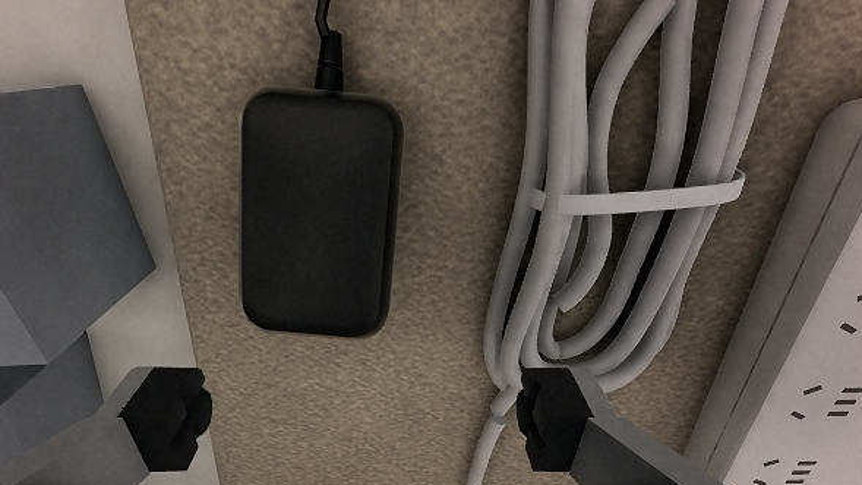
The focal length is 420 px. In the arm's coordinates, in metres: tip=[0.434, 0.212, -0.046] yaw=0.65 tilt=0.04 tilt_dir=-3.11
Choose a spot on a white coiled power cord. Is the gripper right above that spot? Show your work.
White coiled power cord: at (571, 198)
Where the gripper would land: (373, 315)
Error right in the picture ≈ 0.061 m
Error up in the picture ≈ 0.031 m
Picture right, in the arm's axes = (cos(yaw), sin(yaw)) = (cos(0.65), sin(0.65)) = (0.796, 0.605)
Picture up, in the arm's axes = (-sin(yaw), cos(yaw)) = (-0.605, 0.796)
Move = error right × picture right + error up × picture up = 0.061 × (0.796, 0.605) + 0.031 × (-0.605, 0.796) = (0.030, 0.062) m
Target = tip + move = (0.434, 0.212) + (0.030, 0.062) = (0.464, 0.274) m
Distance to move = √(0.030² + 0.062²) = 0.069 m
Lined up (within 0.02 m)? 0.069 ≥ 0.02, so no
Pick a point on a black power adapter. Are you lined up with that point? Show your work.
Black power adapter: at (299, 185)
Where the gripper would land: (373, 315)
Error right in the picture ≈ -0.020 m
Error up in the picture ≈ 0.038 m
Picture right, in the arm's axes = (cos(yaw), sin(yaw)) = (cos(0.65), sin(0.65)) = (0.796, 0.605)
Picture up, in the arm's axes = (-sin(yaw), cos(yaw)) = (-0.605, 0.796)
Move = error right × picture right + error up × picture up = -0.020 × (0.796, 0.605) + 0.038 × (-0.605, 0.796) = (-0.039, 0.018) m
Target = tip + move = (0.434, 0.212) + (-0.039, 0.018) = (0.395, 0.230) m
Distance to move = √((-0.039)² + 0.018²) = 0.043 m
Lined up (within 0.02 m)? 0.043 ≥ 0.02, so no
